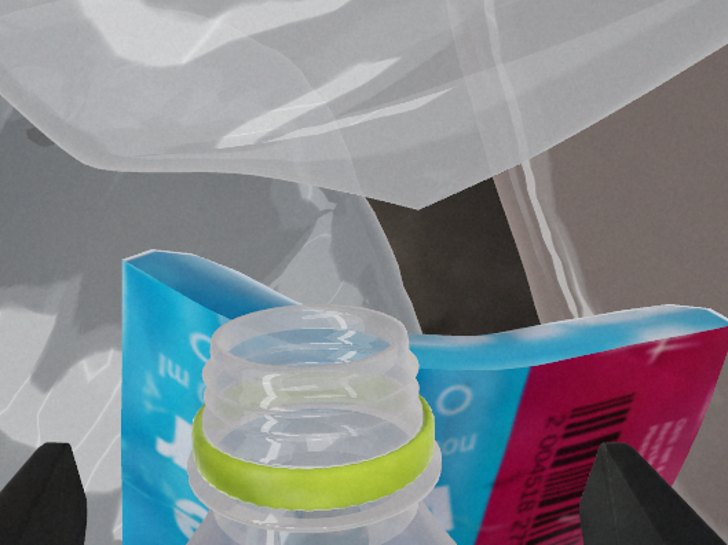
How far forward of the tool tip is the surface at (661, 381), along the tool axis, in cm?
Something like 3.2 centimetres.

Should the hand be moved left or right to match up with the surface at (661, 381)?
Hmm, right.

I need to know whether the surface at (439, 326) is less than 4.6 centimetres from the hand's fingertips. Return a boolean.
False

